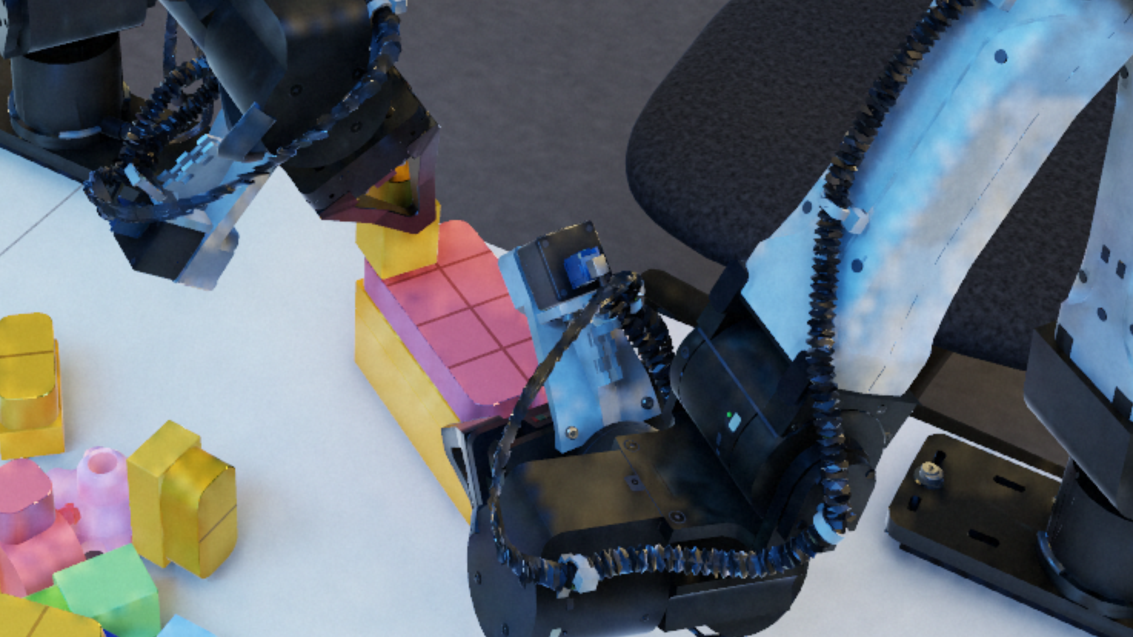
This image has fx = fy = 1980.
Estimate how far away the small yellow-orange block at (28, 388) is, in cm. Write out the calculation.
Real size ~ 7.2 cm
Edge pixels: (24, 314), (32, 456)
Size in pixels = sqrt((32 - 24)**2 + (456 - 314)**2) = 142 px
Depth = focal length * real size / size in pixels = 1980 * 7.2 / 142 = 100.4 cm
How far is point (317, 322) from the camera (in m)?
1.060
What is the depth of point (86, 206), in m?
1.128
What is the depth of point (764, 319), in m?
0.732
